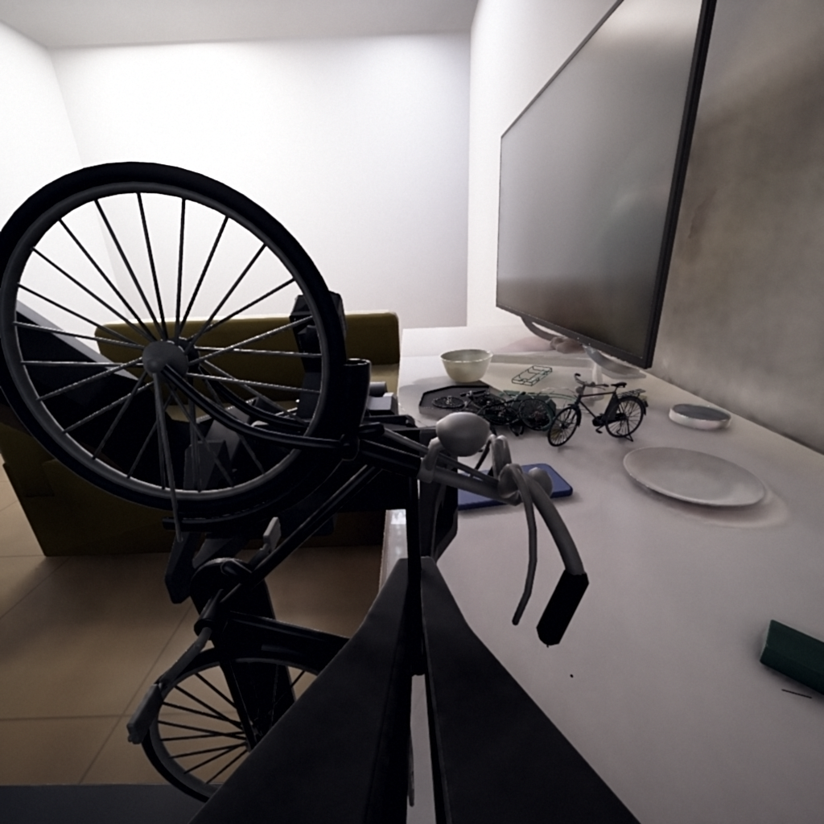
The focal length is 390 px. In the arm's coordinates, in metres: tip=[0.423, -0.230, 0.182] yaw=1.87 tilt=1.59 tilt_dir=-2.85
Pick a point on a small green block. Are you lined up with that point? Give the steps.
Small green block: at (801, 648)
Where the gripper would land if lowered vertically: below the picture
Error right in the picture: about 0.260 m
Error up in the picture: about 0.109 m
Picture right, in the arm's axes = (cos(yaw), sin(yaw)) = (cos(1.87), sin(1.87)) = (-0.295, 0.956)
Picture up, in the arm's axes = (-sin(yaw), cos(yaw)) = (-0.956, -0.295)
Move = error right * picture right + error up * picture up = 0.260 * (-0.295, 0.956) + 0.109 * (-0.956, -0.295) = (-0.181, 0.216) m
New position = tip + move = (0.423, -0.230) + (-0.181, 0.216) = (0.242, -0.014) m
Length of the move = sqrt((-0.181)^2 + 0.216^2) = 0.282 m
Lined up (within 0.02 m)? 0.282 >= 0.02, so no
